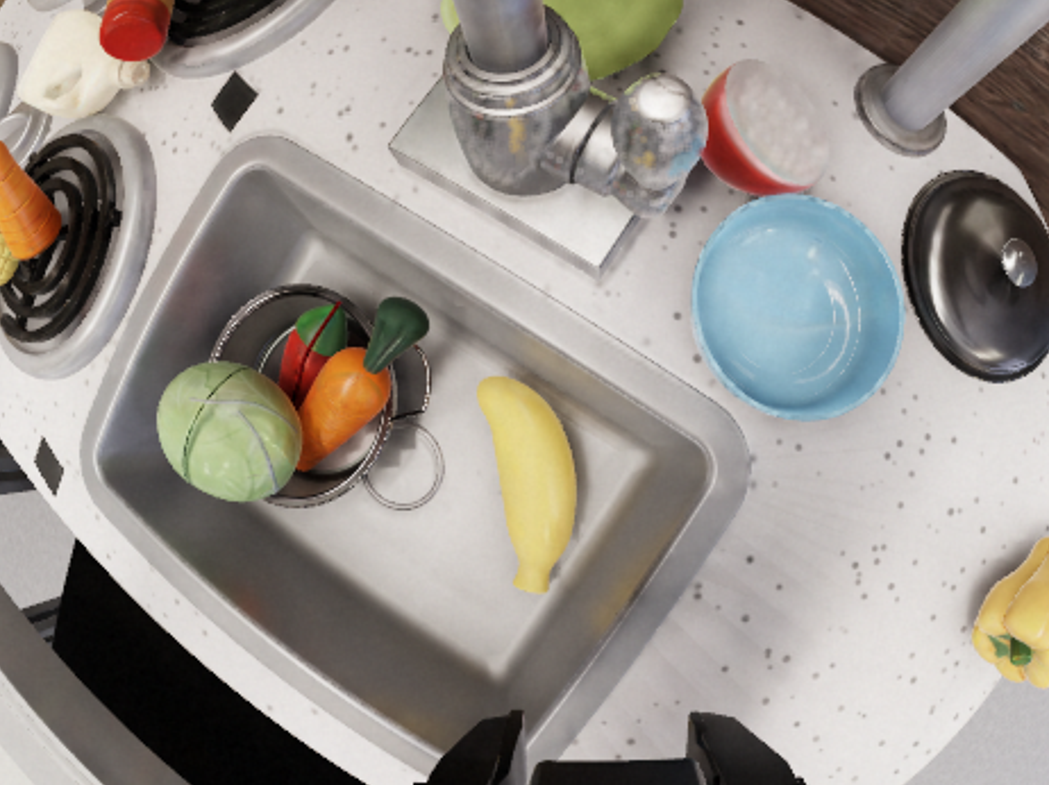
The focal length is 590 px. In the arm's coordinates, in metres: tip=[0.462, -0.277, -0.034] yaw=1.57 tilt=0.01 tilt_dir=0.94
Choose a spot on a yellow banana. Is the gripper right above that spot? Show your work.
Yellow banana: at (546, 454)
Spot straight below the gripper: (602, 666)
Offset right in the picture ≈ -0.023 m
Offset up in the picture ≈ 0.077 m
Picture right, in the arm's axes = (cos(yaw), sin(yaw)) = (cos(1.57), sin(1.57)) = (0.001, 1.000)
Picture up, in the arm's axes = (-sin(yaw), cos(yaw)) = (-1.000, 0.001)
Move = offset right × picture right + offset up × picture up = -0.023 × (0.001, 1.000) + 0.077 × (-1.000, 0.001) = (-0.077, -0.023) m
New position = tip + move = (0.462, -0.277) + (-0.077, -0.023) = (0.385, -0.300) m
Length of the move = √((-0.077)² + (-0.023)²) = 0.080 m
Lined up (within 0.02 m)? 0.080 ≥ 0.02, so no
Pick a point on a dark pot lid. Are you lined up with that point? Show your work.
Dark pot lid: at (988, 289)
Spot straight below the gripper: (602, 666)
Offset right in the picture ≈ 0.155 m
Offset up in the picture ≈ 0.144 m
Picture right, in the arm's axes = (cos(yaw), sin(yaw)) = (cos(1.57), sin(1.57)) = (0.001, 1.000)
Picture up, in the arm's axes = (-sin(yaw), cos(yaw)) = (-1.000, 0.001)
Move = offset right × picture right + offset up × picture up = 0.155 × (0.001, 1.000) + 0.144 × (-1.000, 0.001) = (-0.144, 0.155) m
New position = tip + move = (0.462, -0.277) + (-0.144, 0.155) = (0.318, -0.122) m
Length of the move = √((-0.144)² + 0.155²) = 0.212 m
Lined up (within 0.02 m)? 0.212 ≥ 0.02, so no
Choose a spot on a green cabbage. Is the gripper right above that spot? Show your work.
Green cabbage: at (221, 443)
Spot straight below the gripper: (602, 666)
Offset right in the picture ≈ -0.146 m
Offset up in the picture ≈ 0.082 m
Picture right, in the arm's axes = (cos(yaw), sin(yaw)) = (cos(1.57), sin(1.57)) = (0.001, 1.000)
Picture up, in the arm's axes = (-sin(yaw), cos(yaw)) = (-1.000, 0.001)
Move = offset right × picture right + offset up × picture up = -0.146 × (0.001, 1.000) + 0.082 × (-1.000, 0.001) = (-0.082, -0.146) m
New position = tip + move = (0.462, -0.277) + (-0.082, -0.146) = (0.380, -0.423) m
Length of the move = √((-0.082)² + (-0.146)²) = 0.167 m
Lined up (within 0.02 m)? 0.167 ≥ 0.02, so no
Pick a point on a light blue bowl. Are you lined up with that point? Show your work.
Light blue bowl: at (770, 298)
Spot straight below the gripper: (602, 666)
Offset right in the picture ≈ 0.061 m
Offset up in the picture ≈ 0.136 m
Picture right, in the arm's axes = (cos(yaw), sin(yaw)) = (cos(1.57), sin(1.57)) = (0.001, 1.000)
Picture up, in the arm's axes = (-sin(yaw), cos(yaw)) = (-1.000, 0.001)
Move = offset right × picture right + offset up × picture up = 0.061 × (0.001, 1.000) + 0.136 × (-1.000, 0.001) = (-0.136, 0.061) m
New position = tip + move = (0.462, -0.277) + (-0.136, 0.061) = (0.326, -0.216) m
Length of the move = √((-0.136)² + 0.061²) = 0.149 m
Lined up (within 0.02 m)? 0.149 ≥ 0.02, so no
